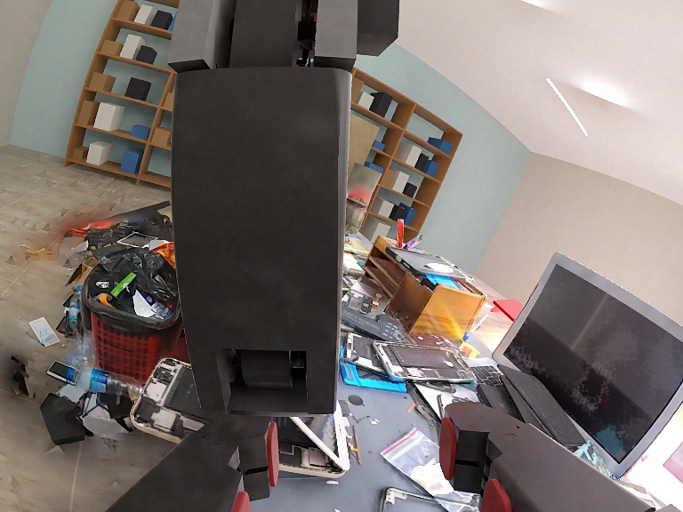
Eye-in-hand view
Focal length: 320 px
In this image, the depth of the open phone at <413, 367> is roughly 38.3 cm.
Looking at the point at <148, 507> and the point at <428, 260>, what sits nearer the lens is the point at <148, 507>.
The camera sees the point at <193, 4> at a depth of 5.1 cm.
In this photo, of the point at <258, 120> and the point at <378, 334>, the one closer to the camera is the point at <258, 120>.
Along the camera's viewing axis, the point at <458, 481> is 12.9 cm out.
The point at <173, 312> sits 89.8 cm from the camera.
